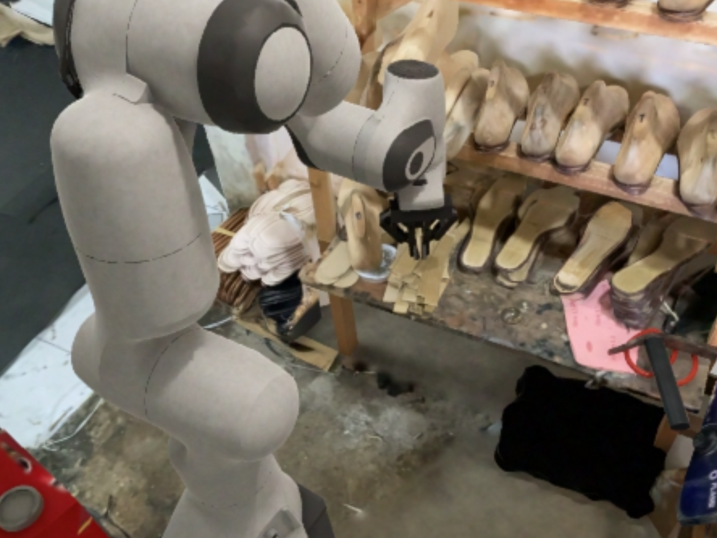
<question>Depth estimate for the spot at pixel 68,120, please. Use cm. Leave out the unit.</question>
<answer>51.8</answer>
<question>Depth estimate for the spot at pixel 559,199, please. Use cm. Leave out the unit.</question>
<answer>129.7</answer>
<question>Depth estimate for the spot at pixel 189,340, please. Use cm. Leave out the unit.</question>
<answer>68.4</answer>
